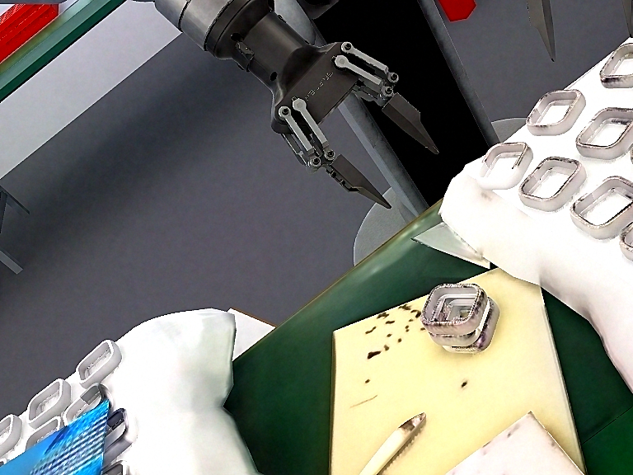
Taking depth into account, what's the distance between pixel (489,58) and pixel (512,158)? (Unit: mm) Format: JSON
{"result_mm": 1848}
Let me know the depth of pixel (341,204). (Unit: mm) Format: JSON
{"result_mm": 2265}
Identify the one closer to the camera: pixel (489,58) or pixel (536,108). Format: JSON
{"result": "pixel (536,108)"}
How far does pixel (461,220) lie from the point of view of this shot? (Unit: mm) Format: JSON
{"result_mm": 643}
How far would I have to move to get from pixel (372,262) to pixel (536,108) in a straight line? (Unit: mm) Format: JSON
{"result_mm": 215}
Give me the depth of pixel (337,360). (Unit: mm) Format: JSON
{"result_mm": 644}
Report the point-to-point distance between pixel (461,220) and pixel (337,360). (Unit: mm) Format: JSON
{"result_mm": 169}
